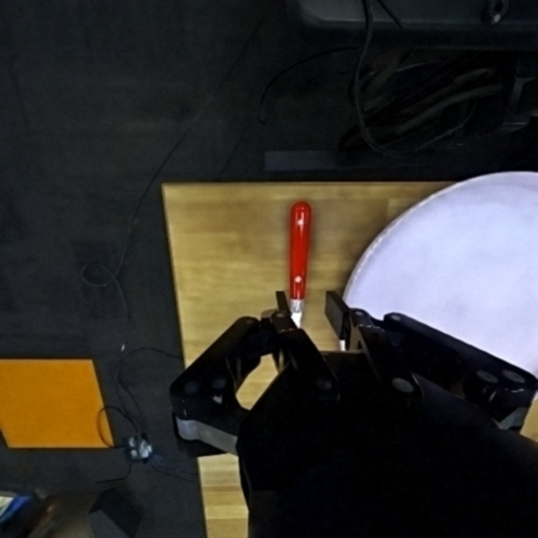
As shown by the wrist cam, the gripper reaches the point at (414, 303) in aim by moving down.
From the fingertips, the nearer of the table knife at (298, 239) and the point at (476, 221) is the table knife.
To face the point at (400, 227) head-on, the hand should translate 3.4 inches to the right and 2.2 inches up.
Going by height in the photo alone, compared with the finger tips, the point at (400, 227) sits higher.
